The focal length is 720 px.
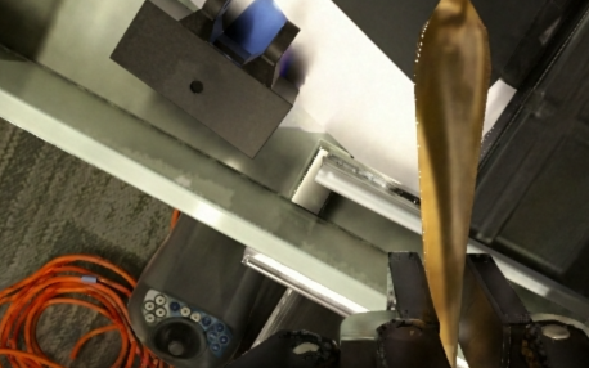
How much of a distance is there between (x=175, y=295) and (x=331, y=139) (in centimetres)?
75.0

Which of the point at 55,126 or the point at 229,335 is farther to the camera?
the point at 229,335

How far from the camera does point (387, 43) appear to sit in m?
0.34

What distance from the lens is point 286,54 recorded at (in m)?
0.34

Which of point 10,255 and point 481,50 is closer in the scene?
point 481,50

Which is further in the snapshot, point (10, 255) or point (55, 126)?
point (10, 255)

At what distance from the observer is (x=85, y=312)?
1170 mm

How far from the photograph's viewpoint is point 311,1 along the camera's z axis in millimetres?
333

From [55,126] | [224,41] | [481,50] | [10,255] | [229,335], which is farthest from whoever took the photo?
[10,255]

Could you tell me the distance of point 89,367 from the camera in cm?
120.0

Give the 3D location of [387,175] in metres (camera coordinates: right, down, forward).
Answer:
(0.046, -0.004, 0.355)

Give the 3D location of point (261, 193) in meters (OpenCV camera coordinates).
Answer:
(-0.016, 0.005, 0.352)

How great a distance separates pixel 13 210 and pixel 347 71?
0.91 meters

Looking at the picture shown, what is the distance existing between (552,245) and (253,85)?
0.15 meters

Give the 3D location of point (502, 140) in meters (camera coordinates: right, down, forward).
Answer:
(0.091, -0.019, 0.312)

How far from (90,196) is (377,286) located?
866 millimetres

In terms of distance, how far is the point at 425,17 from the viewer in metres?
0.33

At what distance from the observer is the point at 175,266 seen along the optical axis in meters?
1.04

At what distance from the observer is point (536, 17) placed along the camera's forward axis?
1.080 feet

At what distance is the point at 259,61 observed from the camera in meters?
0.31

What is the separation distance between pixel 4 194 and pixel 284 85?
0.90 meters

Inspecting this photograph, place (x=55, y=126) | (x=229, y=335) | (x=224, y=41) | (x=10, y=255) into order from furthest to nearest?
(x=10, y=255) → (x=229, y=335) → (x=224, y=41) → (x=55, y=126)

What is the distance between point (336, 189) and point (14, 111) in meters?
0.14
